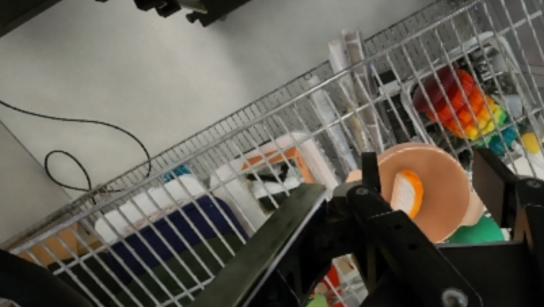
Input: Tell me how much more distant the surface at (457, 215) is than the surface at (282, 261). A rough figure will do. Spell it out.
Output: Twenty-four centimetres
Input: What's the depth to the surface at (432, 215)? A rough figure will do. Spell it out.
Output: Thirty-seven centimetres
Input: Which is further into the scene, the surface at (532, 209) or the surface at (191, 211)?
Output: The surface at (191, 211)
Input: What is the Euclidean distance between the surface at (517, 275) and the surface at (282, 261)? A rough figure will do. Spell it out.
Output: Six centimetres
